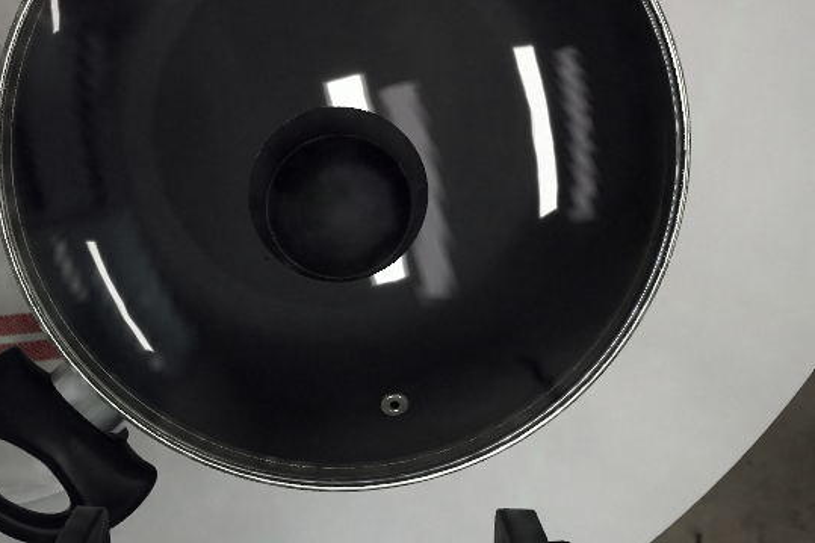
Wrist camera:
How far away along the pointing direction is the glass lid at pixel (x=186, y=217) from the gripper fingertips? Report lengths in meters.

0.137 m

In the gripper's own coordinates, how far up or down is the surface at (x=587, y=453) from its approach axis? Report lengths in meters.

down 0.128 m

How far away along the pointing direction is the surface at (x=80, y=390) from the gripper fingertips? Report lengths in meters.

0.166 m

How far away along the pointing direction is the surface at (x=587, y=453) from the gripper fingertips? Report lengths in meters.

0.269 m

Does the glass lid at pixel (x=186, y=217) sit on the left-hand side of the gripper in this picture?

yes

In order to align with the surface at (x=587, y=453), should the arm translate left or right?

right

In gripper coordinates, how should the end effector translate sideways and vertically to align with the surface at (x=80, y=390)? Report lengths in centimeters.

left 9.1 cm, down 4.7 cm

